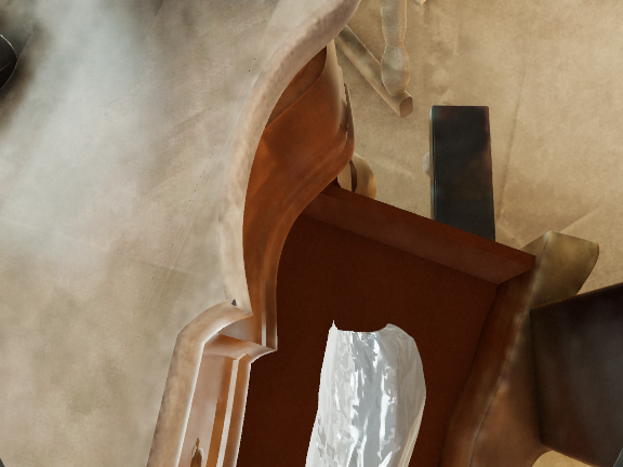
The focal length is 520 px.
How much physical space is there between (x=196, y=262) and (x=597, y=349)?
170mm

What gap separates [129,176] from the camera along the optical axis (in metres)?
0.174

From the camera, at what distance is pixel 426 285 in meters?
0.382

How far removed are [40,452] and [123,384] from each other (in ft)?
0.098

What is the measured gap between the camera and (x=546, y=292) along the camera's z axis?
0.297m

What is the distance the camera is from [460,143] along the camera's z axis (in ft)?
2.046

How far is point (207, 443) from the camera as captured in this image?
0.230 metres

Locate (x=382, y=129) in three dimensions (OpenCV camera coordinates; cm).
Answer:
(10.5, -15.5, 76.6)

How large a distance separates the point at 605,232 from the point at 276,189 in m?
0.622

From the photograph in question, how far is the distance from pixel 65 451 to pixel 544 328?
0.229 m

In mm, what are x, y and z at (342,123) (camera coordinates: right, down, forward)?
(16, -57, 269)

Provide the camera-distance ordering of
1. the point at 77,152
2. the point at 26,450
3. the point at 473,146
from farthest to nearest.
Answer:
the point at 473,146 → the point at 77,152 → the point at 26,450

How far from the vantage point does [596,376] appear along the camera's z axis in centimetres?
21.6

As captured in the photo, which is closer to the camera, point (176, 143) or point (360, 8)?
point (176, 143)

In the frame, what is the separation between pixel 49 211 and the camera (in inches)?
6.81

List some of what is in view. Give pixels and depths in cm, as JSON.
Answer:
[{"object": "clear plastic packaging", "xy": [386, 408], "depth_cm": 29.8}, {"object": "wooden furniture", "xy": [388, 74], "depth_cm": 65.9}]

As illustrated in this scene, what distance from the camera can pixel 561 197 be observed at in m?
0.724

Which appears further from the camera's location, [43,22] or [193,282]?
[43,22]
